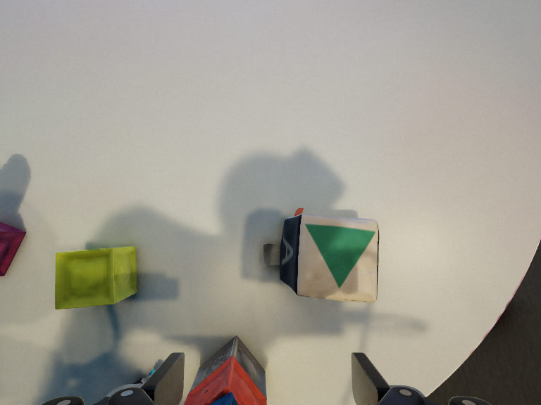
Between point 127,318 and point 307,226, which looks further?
point 127,318

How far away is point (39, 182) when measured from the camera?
0.324 meters

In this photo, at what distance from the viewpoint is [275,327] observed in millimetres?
323

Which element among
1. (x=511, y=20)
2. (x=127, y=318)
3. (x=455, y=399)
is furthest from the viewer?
(x=511, y=20)

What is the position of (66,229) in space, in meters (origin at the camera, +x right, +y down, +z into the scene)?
(-0.237, 0.032, 0.321)

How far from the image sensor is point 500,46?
380 millimetres

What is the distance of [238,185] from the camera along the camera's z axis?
33.8cm

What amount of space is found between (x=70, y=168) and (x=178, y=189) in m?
0.130

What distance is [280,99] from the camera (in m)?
0.353

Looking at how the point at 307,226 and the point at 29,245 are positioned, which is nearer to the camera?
the point at 307,226

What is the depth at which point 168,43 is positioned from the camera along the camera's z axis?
0.352 metres

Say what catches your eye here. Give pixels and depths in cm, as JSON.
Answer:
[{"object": "yellow-green block", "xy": [96, 266], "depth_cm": 27.1}, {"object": "red block", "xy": [244, 394], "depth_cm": 23.3}]

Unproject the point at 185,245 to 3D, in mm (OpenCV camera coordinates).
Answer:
(-101, 51, 327)

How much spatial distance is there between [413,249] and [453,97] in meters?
0.211

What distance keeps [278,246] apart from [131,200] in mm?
184

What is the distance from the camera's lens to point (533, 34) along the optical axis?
0.385 m

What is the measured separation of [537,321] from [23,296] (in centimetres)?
160.0

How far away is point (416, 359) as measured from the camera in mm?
329
